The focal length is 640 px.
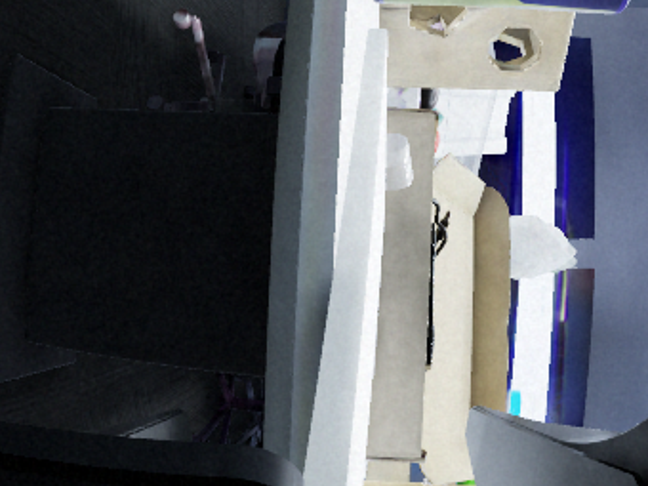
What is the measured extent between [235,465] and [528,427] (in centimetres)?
9.0

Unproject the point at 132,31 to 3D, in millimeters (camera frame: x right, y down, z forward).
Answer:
(-570, -609, 1754)

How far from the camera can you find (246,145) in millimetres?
1242

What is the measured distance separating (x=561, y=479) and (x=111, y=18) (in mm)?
1754

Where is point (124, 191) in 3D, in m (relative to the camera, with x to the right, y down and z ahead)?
(-0.408, -0.097, 1.268)

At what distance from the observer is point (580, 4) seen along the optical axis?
0.964 ft

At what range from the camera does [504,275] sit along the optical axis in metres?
0.669

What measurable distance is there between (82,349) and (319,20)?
1.234 meters

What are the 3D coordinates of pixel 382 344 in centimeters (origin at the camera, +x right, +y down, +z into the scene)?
(3.9, 6.9, 43.3)

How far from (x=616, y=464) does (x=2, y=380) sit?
1.357 metres

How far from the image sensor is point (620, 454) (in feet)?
0.257

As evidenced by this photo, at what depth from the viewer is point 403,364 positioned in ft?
1.405

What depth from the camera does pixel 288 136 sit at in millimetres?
207

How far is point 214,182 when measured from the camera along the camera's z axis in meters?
1.248

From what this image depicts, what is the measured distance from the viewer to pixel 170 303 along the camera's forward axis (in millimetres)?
1251

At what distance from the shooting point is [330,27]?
181 mm
